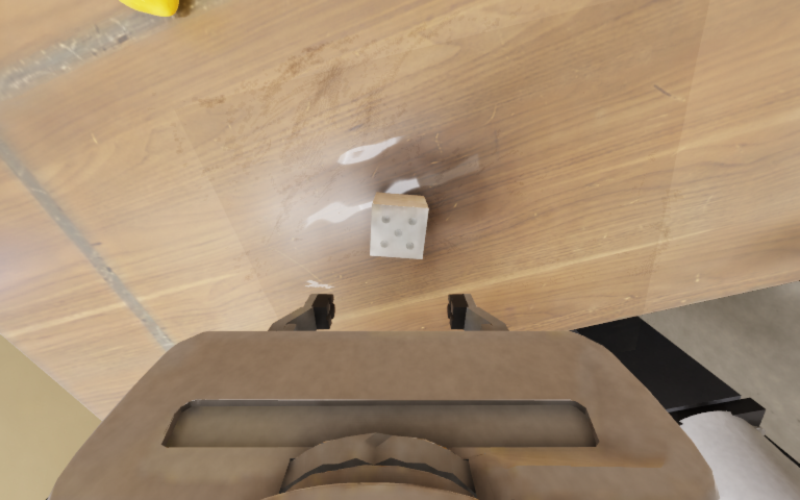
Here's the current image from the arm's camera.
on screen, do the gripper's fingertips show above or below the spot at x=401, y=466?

Above.

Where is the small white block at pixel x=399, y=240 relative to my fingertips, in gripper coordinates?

0.6 cm right, 1.2 cm up, 8.5 cm forward.

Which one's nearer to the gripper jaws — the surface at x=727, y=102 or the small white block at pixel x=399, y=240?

The small white block at pixel x=399, y=240.

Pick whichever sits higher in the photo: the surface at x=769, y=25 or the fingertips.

The surface at x=769, y=25.

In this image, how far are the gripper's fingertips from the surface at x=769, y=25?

~41.1 cm.

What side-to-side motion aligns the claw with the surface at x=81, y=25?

27.5 cm left.

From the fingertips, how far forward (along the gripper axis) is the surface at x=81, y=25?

~14.0 cm.

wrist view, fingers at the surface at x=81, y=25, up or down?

Up.

